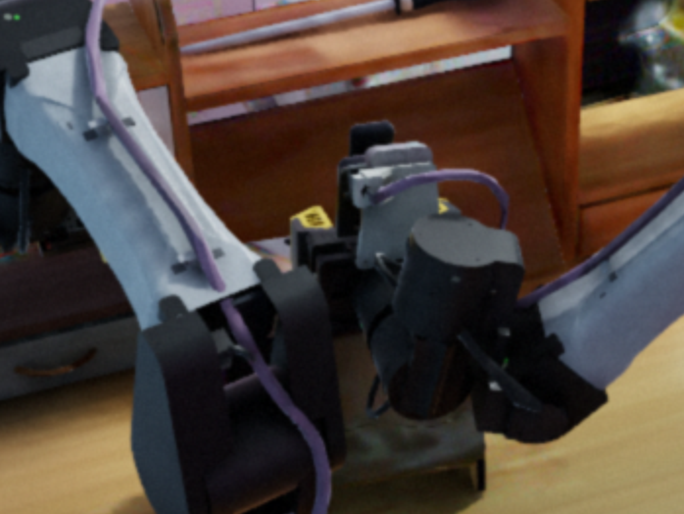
Point (340, 346): more than 300 centimeters from the lens or not?
(A) No
(B) Yes
Answer:
A
how far away is point (55, 114) from the drawer seen at (65, 350)
(A) 40 centimeters
(B) 65 centimeters
(C) 24 centimeters
Answer:
B
Depth reading at the drawer seen at (65, 350)?
(A) 153 centimeters
(B) 281 centimeters
Answer:
A
what is distance of point (528, 226) to the camera
(A) 78 centimeters
(B) 113 centimeters
(C) 164 centimeters
(D) 239 centimeters
Answer:
C
Please determine how far apart point (488, 91) and point (528, 226) are.
(A) 13 centimeters
(B) 8 centimeters
(C) 23 centimeters
Answer:
A
